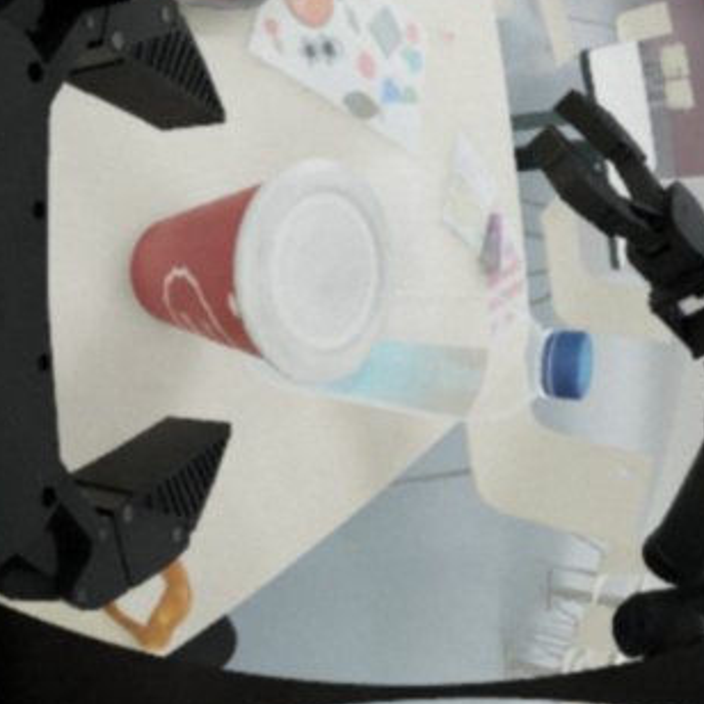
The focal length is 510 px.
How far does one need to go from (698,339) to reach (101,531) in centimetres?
47.3

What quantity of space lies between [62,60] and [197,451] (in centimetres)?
11.9

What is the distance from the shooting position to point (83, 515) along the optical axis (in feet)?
0.33

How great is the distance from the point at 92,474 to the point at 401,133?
1.313 ft

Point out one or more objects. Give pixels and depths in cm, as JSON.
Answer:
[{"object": "flat square package", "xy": [469, 200], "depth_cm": 53.3}, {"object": "colourful patterned sheet", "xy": [302, 37], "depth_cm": 32.8}]

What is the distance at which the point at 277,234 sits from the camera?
0.604 feet

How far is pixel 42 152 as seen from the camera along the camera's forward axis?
0.225ft

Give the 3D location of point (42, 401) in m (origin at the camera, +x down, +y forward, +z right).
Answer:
(0.010, 0.074, -0.051)

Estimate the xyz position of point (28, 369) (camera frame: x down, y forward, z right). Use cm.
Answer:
(0.5, 7.1, -5.1)

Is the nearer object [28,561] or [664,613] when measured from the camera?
[28,561]

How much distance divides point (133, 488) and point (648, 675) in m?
0.13

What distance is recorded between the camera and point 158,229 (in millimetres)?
247

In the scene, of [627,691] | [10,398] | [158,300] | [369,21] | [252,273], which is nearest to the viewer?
[627,691]

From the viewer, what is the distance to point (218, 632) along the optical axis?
842mm

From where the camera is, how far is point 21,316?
6.9cm

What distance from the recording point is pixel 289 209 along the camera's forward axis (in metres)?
0.18

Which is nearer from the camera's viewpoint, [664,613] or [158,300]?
[158,300]

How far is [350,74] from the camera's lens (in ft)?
1.23
